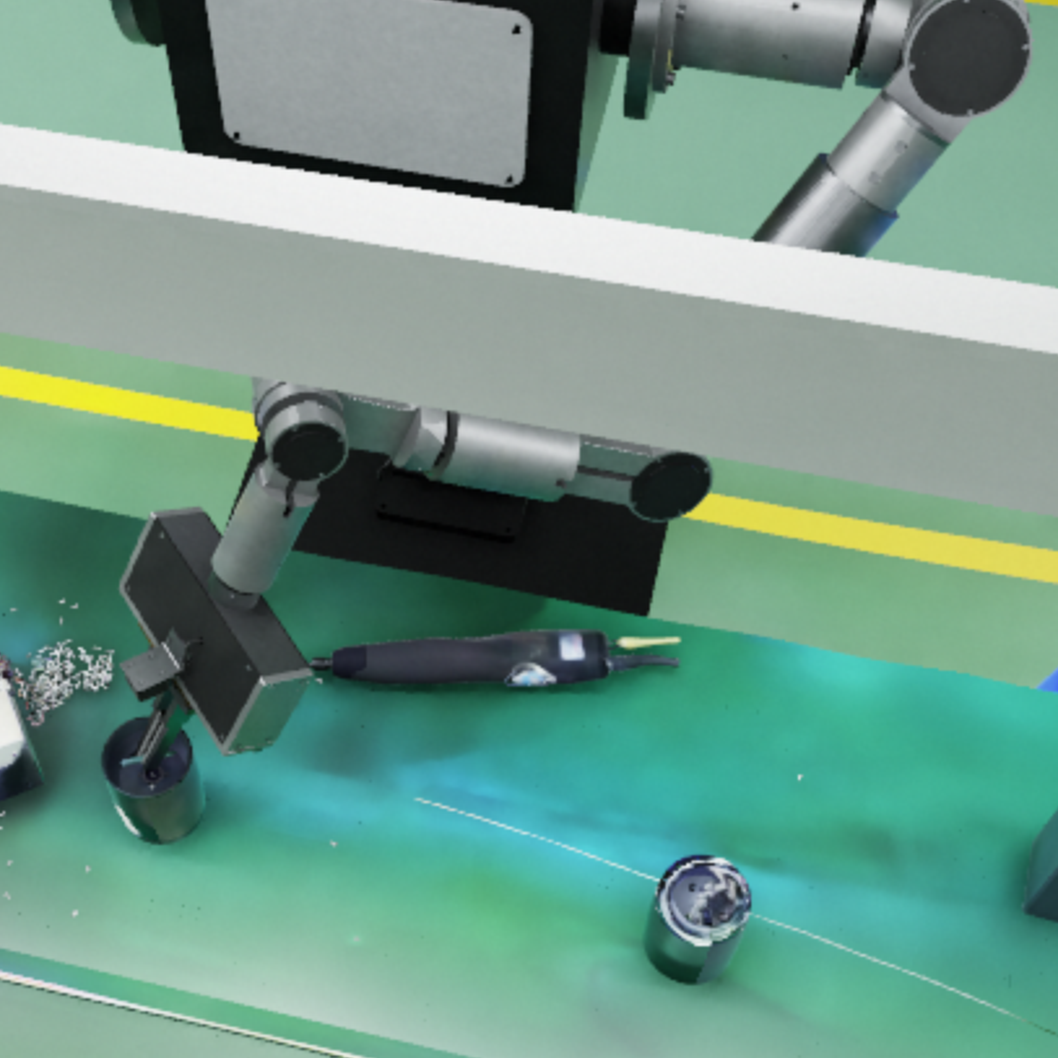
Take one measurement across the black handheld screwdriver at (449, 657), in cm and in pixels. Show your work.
Physical size ≈ 26.9 cm
Edges: (332, 657), (662, 657)
Apparent size = 662 − 332 = 330 px
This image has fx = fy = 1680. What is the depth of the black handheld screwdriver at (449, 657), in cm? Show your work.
Distance from the camera = focal length × physical size ÷ apparent size = 1680 × 26.9 ÷ 330 = 136.9 cm
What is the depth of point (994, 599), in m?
2.27
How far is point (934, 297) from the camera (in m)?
0.44
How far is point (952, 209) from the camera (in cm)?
259.6
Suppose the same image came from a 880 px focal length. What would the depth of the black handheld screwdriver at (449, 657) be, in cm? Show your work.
Distance from the camera = focal length × physical size ÷ apparent size = 880 × 26.9 ÷ 330 = 71.7 cm
